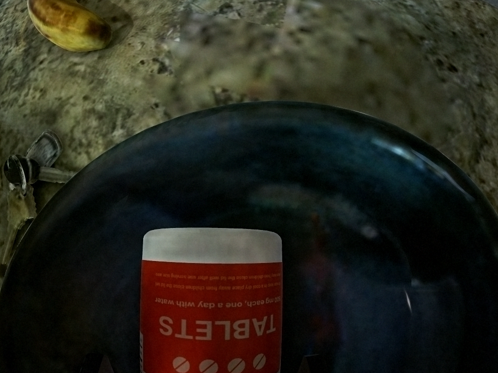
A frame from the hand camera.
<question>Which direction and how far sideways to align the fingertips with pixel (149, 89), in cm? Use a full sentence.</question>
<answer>The left/right gap between the gripper fingers and pixel (149, 89) measures 3.5 cm left.</answer>
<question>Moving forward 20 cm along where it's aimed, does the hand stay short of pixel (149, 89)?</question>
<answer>no</answer>
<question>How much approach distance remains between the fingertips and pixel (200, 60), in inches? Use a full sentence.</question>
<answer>The fingertips would draw even with pixel (200, 60) after a forward move of 4.8 in.</answer>
